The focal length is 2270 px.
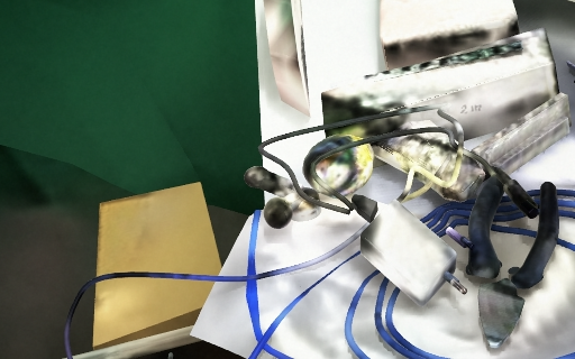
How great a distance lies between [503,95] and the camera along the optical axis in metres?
1.59

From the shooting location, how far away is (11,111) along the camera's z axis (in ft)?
7.16

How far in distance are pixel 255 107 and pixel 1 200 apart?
37.4cm

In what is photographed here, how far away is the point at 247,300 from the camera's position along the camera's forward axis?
1493 mm

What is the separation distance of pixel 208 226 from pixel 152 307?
128 millimetres

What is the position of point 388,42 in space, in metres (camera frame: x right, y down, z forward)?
(0.074, -0.102, 1.674)

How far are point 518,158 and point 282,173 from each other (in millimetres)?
173

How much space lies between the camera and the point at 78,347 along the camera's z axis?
255.5 cm

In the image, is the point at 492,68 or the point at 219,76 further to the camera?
the point at 219,76

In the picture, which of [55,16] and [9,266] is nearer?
[55,16]

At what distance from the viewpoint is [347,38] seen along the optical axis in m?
1.77

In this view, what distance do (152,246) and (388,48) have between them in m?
0.50

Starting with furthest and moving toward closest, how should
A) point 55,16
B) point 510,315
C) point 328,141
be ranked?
point 55,16 → point 328,141 → point 510,315

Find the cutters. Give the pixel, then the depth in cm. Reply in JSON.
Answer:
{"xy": [503, 310], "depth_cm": 141.9}

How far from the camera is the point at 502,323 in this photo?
1406 mm

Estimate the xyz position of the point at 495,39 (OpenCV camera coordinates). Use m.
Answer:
(0.154, -0.103, 1.676)

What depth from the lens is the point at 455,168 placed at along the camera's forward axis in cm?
148.8

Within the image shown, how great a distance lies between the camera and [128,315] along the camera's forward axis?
2.02 meters
